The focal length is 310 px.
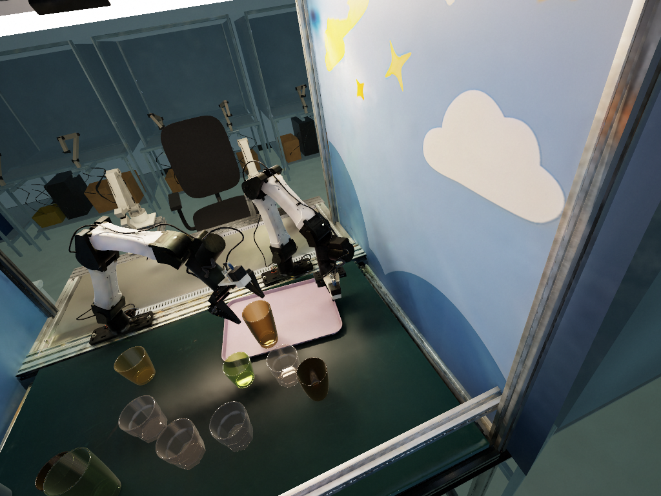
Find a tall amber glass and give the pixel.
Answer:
[264, 333]

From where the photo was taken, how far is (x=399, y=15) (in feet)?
1.898

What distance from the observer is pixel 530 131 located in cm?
40.6

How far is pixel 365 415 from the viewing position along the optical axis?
2.460 ft

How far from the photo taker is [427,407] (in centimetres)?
74.4

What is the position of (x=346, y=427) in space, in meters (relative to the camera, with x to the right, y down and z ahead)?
(0.039, 0.427, 0.733)

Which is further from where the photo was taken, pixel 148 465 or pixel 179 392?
pixel 179 392

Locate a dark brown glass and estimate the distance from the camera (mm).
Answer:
[308,380], 816 mm

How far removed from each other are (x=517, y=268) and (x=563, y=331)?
0.109m

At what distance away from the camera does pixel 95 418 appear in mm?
844

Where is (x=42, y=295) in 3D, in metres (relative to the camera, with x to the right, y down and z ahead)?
(-1.103, 0.181, 1.182)

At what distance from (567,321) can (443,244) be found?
0.942 feet

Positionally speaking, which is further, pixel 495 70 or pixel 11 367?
pixel 11 367

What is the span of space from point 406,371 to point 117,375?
0.867 meters

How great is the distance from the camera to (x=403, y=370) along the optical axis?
32.63 inches

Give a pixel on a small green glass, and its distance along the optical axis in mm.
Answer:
(237, 362), 874 mm

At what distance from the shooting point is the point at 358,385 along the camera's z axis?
81.2 cm

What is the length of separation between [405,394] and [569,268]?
0.532 m

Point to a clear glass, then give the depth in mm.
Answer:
[178,451], 732 mm

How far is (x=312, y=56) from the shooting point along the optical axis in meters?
1.070

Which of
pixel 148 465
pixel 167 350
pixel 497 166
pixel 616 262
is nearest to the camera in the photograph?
pixel 616 262
